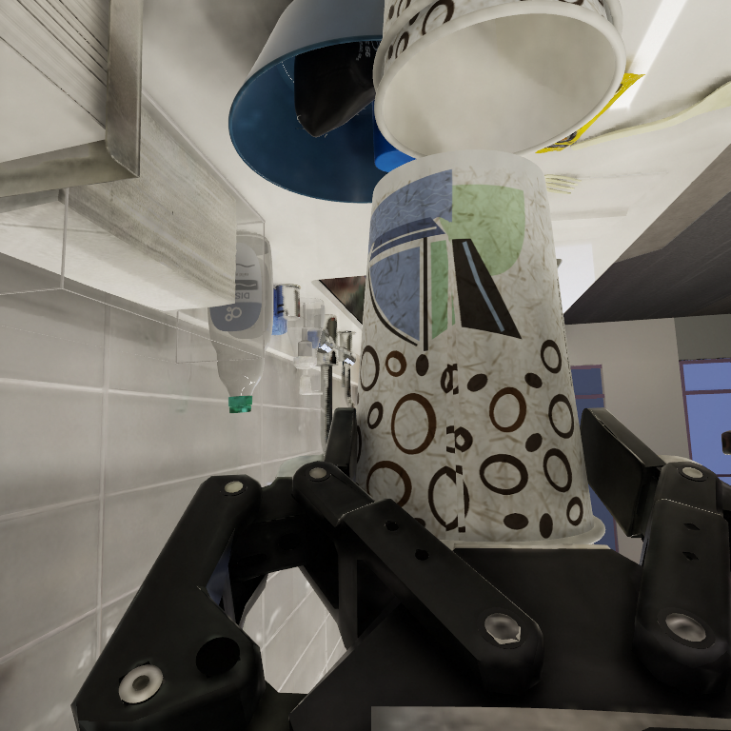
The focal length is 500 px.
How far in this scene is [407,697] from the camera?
0.07 metres

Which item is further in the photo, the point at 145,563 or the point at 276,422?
the point at 276,422

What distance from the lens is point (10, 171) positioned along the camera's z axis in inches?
11.11

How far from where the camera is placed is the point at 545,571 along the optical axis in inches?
3.56

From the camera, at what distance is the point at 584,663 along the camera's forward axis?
0.07 meters

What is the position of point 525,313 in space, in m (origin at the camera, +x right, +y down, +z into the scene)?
(0.046, -0.015, 0.142)

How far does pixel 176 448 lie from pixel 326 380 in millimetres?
504

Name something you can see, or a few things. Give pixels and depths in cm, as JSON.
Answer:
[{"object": "clear soap dispenser", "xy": [306, 339], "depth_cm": 93.5}, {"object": "plastic spoon", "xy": [722, 93], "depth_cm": 38.4}]

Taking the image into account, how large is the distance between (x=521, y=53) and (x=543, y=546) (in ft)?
0.71

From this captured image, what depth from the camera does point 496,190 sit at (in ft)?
0.48

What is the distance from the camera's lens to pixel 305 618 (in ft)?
3.50

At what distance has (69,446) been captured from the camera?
0.45m

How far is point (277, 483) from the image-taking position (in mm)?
123

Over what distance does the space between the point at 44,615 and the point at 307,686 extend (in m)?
0.82

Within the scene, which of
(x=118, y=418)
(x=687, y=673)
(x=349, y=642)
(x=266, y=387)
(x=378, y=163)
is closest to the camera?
(x=687, y=673)

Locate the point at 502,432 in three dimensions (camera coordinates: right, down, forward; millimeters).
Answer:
(36, 18, 132)

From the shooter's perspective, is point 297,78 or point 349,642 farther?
point 297,78

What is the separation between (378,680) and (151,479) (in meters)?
0.55
